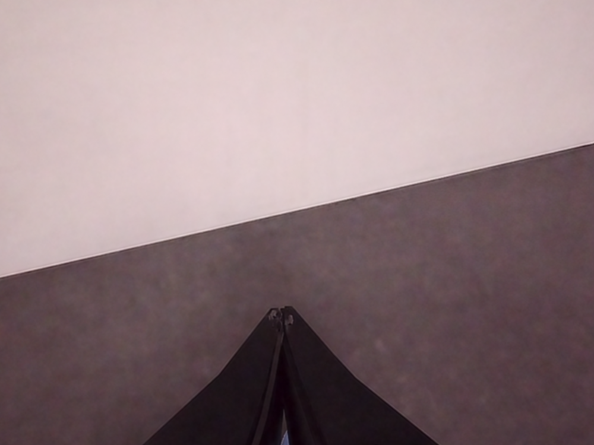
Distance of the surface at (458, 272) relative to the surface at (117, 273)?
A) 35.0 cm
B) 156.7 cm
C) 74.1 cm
A)
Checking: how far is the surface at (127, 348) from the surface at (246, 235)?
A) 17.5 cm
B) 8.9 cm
A)
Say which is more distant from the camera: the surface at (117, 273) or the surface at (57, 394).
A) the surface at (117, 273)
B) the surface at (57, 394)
A)
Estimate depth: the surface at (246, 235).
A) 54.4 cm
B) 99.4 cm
A)
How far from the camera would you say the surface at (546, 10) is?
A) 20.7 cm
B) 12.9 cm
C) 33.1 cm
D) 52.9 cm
D)
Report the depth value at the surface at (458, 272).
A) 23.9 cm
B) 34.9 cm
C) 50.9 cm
C)
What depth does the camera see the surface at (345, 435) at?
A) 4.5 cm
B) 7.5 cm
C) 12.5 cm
B)
